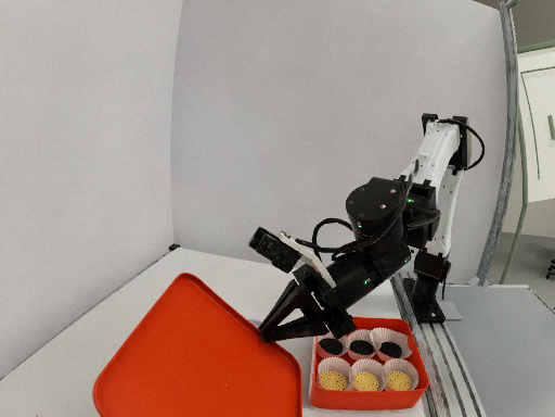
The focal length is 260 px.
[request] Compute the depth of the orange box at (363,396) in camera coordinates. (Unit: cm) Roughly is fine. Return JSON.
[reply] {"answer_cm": 30}
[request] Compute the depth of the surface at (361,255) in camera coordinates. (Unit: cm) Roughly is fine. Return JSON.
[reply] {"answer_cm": 29}
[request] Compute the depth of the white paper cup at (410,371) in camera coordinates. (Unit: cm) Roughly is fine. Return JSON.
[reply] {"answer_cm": 36}
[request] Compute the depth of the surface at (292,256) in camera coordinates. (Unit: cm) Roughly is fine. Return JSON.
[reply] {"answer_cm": 27}
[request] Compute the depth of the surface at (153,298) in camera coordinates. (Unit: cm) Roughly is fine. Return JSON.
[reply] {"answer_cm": 57}
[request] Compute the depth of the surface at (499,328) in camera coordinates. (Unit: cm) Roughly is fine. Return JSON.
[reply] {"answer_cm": 47}
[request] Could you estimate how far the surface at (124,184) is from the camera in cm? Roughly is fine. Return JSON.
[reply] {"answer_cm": 62}
